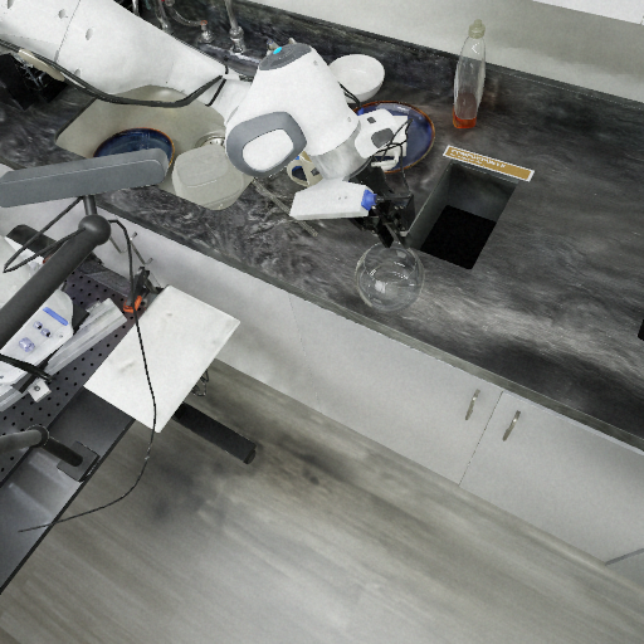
Operator: What depth would a depth sensor at the camera report for the clear soap bottle located at (474, 59)?
Robot: 1110 mm
Operator: Length of the straight line joining point (73, 443) and the clear soap bottle located at (474, 59)?
Robot: 1084 mm
Operator: Could you check if the clear glass container located at (388, 281) is closer to the camera than 600 mm?
Robot: no
